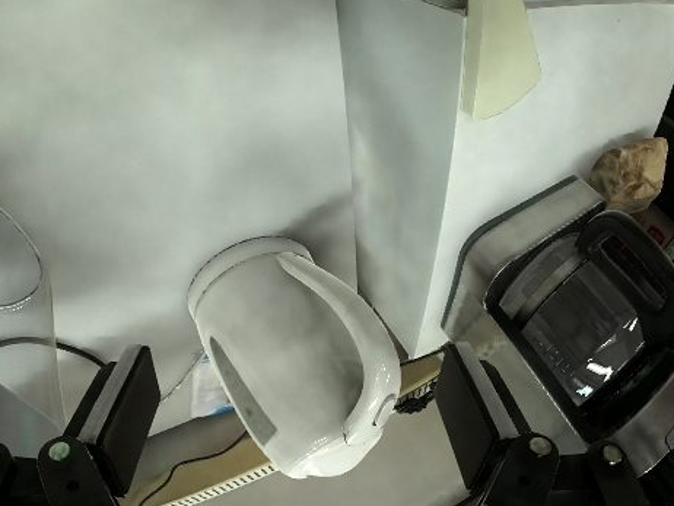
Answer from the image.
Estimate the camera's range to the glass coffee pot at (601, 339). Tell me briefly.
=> The camera is separated from the glass coffee pot at (601, 339) by 31.2 cm.
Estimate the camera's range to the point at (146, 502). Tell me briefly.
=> The camera is separated from the point at (146, 502) by 52.6 cm.
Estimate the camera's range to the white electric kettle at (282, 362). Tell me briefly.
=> The camera is separated from the white electric kettle at (282, 362) by 34.1 cm.
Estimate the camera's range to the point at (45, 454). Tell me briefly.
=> The camera is separated from the point at (45, 454) by 6.1 cm.
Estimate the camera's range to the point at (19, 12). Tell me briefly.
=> The camera is separated from the point at (19, 12) by 17.4 cm.
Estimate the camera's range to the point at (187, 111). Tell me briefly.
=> The camera is separated from the point at (187, 111) by 29.6 cm.
